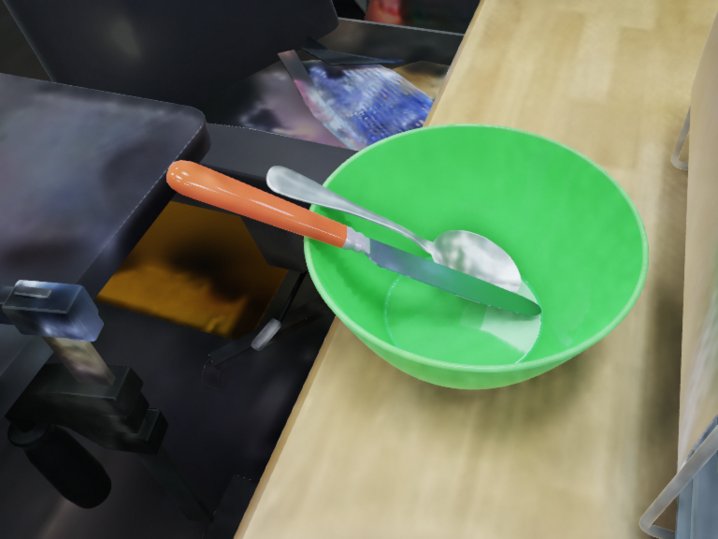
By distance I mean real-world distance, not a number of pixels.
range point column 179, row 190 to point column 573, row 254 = 20.3 cm.
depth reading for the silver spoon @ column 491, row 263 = 36.5 cm.
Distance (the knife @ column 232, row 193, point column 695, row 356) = 19.9 cm.
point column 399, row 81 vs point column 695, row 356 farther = Point column 399, row 81.
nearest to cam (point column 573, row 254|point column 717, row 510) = Point column 717, row 510.
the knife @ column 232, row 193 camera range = 28.2 cm.
